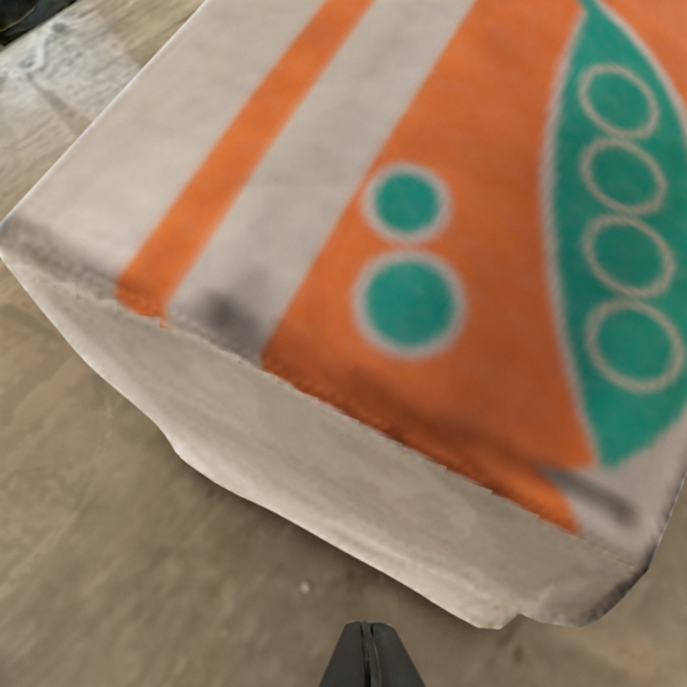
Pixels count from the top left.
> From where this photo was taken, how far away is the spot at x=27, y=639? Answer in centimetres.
Approximately 15 centimetres.
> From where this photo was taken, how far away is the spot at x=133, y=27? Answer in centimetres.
Approximately 25 centimetres.
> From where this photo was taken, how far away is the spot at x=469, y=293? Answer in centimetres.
Approximately 7 centimetres.
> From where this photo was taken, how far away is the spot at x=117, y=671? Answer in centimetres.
Approximately 15 centimetres.
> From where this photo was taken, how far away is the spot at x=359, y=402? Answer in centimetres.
Approximately 7 centimetres.
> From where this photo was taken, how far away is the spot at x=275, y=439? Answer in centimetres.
Approximately 8 centimetres.
